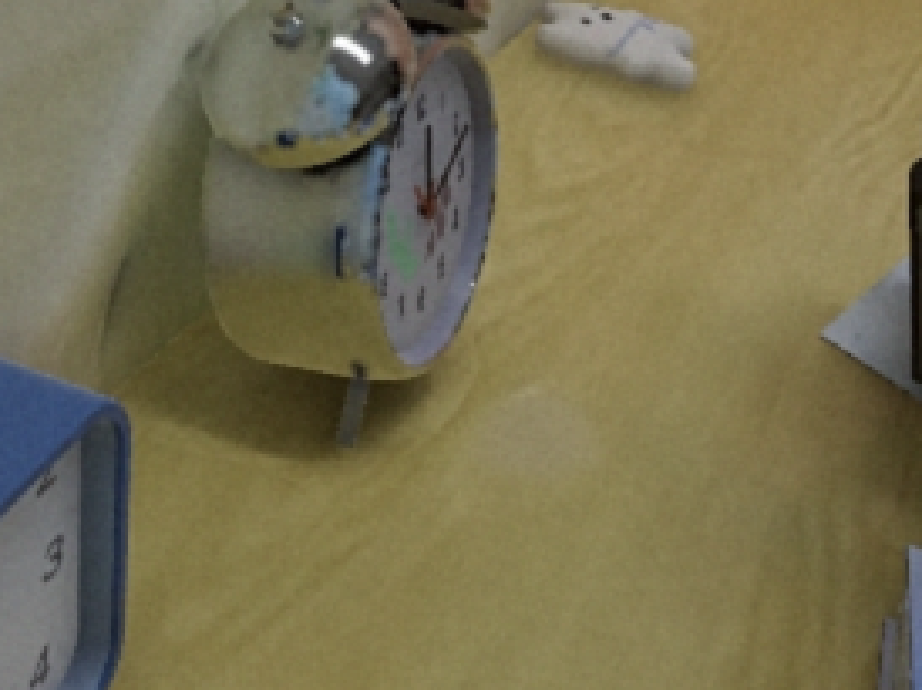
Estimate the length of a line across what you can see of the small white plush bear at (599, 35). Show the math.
Real size ~ 7.8 cm
Edge pixels: (542, 17), (696, 68)
Apparent size = sqrt((696 - 542)**2 + (68 - 17)**2) = 162 px
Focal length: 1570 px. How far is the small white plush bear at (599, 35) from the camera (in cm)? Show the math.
Distance from the camera = focal length * real size / apparent size = 1570 * 7.8 / 162 = 75.6 cm
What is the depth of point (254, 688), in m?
0.402
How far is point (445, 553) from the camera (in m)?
0.452
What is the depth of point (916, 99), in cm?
74.7
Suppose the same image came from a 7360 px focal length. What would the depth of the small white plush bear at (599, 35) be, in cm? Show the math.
Distance from the camera = focal length * real size / apparent size = 7360 * 7.8 / 162 = 354.4 cm
